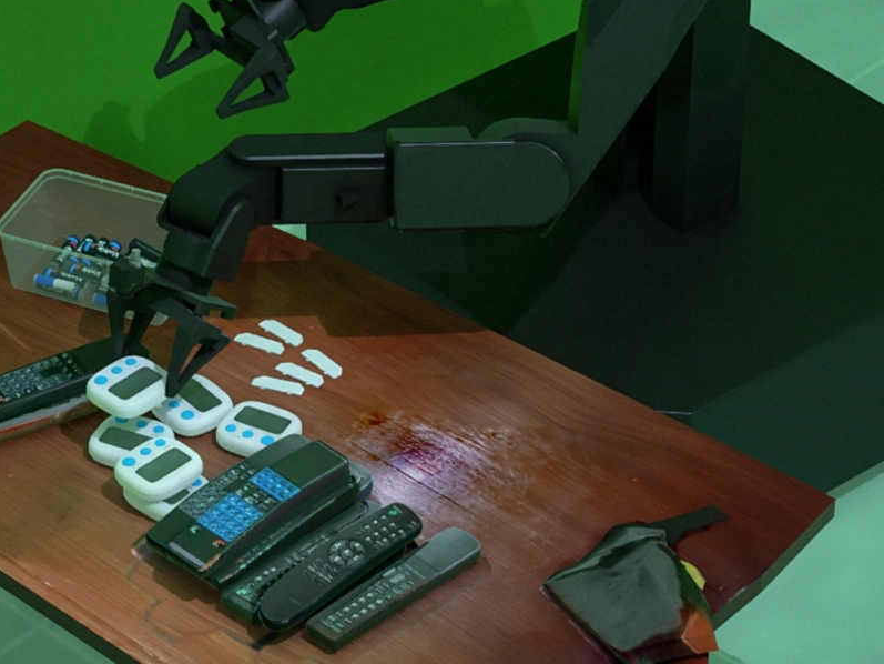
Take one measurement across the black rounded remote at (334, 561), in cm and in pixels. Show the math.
Actual size ≈ 4.6 cm
Endpoints: (321, 544), (350, 583)
Size in pixels = √((350 - 321)² + (583 - 544)²) = 49 px
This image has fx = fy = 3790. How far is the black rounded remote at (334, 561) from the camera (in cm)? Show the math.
Depth = focal length × actual size / size in pixels = 3790 × 4.6 / 49 = 355.8 cm
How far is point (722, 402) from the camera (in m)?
3.792
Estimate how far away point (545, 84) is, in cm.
424.8
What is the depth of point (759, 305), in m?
3.910
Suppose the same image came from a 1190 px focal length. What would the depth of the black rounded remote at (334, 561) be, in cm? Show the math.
Depth = focal length × actual size / size in pixels = 1190 × 4.6 / 49 = 111.7 cm
